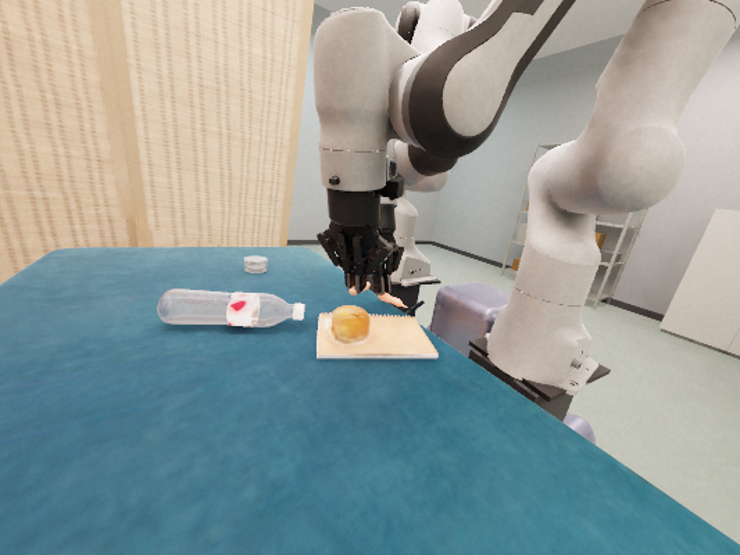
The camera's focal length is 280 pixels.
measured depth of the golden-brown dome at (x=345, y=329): 48.0 cm
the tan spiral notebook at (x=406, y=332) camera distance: 55.1 cm
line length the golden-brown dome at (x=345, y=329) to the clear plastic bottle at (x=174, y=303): 28.5 cm
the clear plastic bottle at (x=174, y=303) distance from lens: 48.4 cm
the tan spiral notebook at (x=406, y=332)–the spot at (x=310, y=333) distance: 18.6 cm
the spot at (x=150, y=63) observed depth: 89.3 cm
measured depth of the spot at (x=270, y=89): 102.4 cm
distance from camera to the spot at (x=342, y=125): 31.6 cm
